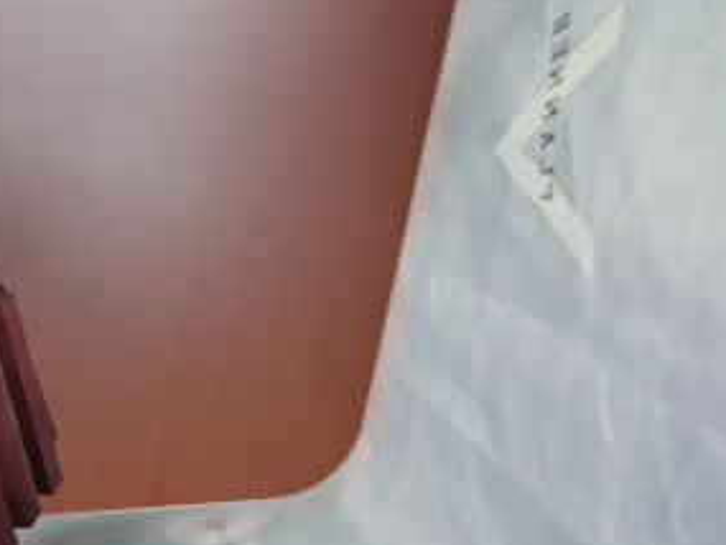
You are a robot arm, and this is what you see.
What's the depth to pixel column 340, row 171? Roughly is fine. 0.42 m
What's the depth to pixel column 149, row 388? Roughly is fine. 0.42 m
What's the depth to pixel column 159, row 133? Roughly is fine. 0.38 m
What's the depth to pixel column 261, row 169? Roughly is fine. 0.40 m
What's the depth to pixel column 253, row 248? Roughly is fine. 0.42 m
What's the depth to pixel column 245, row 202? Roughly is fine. 0.41 m
